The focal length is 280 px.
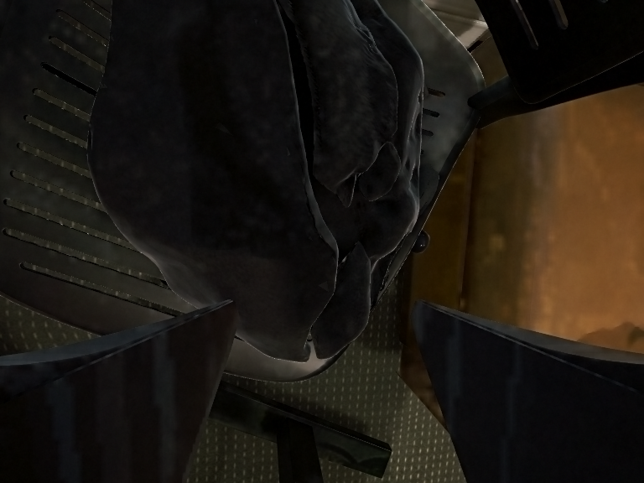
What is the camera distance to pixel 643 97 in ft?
1.458

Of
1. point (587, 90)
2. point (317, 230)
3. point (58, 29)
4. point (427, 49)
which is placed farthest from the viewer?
point (427, 49)

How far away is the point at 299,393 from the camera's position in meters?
0.817

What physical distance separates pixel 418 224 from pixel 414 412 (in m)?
0.821

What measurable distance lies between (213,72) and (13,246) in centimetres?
26.3

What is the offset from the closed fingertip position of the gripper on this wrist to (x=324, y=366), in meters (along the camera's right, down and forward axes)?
(0.002, 0.114, 0.204)

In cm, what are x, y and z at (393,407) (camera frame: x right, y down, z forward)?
(22.4, 51.6, 88.1)

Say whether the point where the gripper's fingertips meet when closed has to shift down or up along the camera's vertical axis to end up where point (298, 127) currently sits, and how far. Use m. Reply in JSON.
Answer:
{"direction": "up", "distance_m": 0.094}

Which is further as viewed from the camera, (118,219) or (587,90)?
(587,90)

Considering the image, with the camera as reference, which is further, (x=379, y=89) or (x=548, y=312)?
(x=548, y=312)

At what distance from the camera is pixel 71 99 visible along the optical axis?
27.1 cm

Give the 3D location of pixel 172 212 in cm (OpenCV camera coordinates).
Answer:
(-9.4, -1.8, 17.8)

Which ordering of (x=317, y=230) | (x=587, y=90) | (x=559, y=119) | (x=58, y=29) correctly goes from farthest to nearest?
(x=559, y=119)
(x=58, y=29)
(x=587, y=90)
(x=317, y=230)

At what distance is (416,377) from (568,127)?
584mm

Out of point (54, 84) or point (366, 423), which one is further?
point (366, 423)

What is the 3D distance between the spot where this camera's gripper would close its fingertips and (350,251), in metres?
0.129

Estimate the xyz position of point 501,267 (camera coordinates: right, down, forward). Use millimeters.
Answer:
(296, 43, 464)

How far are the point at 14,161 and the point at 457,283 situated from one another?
2.138 feet

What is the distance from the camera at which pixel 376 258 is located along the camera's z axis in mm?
268

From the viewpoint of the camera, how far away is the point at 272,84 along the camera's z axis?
0.166m

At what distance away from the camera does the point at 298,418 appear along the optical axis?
0.727 metres

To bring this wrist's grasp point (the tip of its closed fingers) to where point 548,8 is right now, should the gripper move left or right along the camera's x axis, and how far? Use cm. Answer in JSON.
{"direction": "right", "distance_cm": 16.6}

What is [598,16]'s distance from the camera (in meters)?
0.188

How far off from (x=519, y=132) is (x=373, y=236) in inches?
14.80

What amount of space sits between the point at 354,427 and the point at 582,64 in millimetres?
955

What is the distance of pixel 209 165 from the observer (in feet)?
0.579

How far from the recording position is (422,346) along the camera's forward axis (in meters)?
0.107
